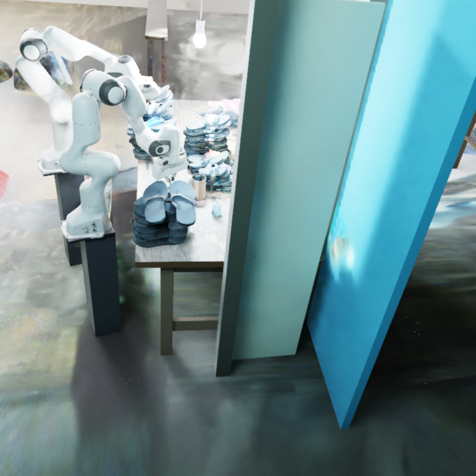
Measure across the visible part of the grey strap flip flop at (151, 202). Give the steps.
Real size ≈ 9.3 cm
Opposite edges: (143, 202), (164, 202)
Size in the image = 164 − 143 = 21 px
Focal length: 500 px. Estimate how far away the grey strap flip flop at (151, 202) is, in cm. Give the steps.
Depth = focal length × real size / size in the image = 500 × 9.3 / 21 = 221.4 cm
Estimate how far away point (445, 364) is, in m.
2.712
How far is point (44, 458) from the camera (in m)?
2.115
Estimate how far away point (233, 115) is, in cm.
323.1
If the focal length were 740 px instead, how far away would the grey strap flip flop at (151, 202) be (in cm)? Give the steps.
Depth = focal length × real size / size in the image = 740 × 9.3 / 21 = 327.7 cm
